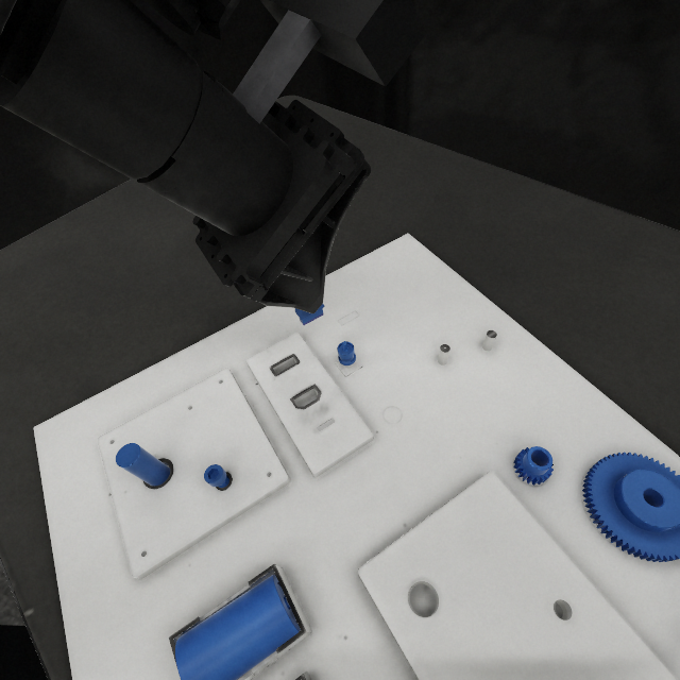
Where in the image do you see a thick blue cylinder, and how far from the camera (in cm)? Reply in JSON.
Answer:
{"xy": [239, 629], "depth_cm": 20.9}

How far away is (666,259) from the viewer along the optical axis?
0.378 meters

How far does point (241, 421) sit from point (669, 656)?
11.19 inches

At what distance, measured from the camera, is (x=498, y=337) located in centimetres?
33.8

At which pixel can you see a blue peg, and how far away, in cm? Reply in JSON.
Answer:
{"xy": [130, 455], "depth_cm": 25.5}

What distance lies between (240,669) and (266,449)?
123mm

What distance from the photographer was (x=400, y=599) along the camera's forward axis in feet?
0.743

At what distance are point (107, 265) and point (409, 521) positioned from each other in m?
0.413

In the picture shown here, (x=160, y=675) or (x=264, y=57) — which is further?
(x=160, y=675)

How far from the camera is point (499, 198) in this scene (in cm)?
45.5

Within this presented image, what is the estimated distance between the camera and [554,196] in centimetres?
44.8

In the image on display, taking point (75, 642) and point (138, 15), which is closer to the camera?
point (138, 15)

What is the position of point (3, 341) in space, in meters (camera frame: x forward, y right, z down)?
(0.401, -0.333, 0.002)

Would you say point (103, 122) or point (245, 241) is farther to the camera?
point (245, 241)

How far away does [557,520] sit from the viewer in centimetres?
25.4

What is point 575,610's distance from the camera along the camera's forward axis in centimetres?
21.6

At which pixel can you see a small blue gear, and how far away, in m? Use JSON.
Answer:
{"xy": [540, 463], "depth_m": 0.270}

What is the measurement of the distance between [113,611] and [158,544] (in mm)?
44

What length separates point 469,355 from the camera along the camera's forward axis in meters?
0.331

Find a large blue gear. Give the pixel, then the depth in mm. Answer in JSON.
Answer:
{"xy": [619, 492], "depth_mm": 244}

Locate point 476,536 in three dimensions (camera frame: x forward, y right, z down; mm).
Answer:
(241, 81, 117)
